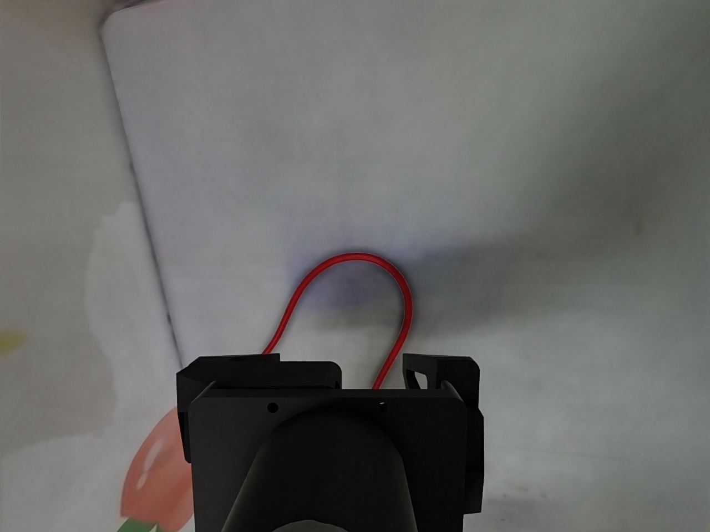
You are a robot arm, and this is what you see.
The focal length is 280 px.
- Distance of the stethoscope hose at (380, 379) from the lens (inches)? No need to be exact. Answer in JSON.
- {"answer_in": 13}
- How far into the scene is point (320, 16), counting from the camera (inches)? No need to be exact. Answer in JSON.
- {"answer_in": 10}
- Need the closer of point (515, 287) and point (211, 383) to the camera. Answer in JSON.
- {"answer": "point (211, 383)"}
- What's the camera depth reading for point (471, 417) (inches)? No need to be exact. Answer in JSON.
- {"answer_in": 5}
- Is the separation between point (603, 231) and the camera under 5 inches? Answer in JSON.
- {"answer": false}
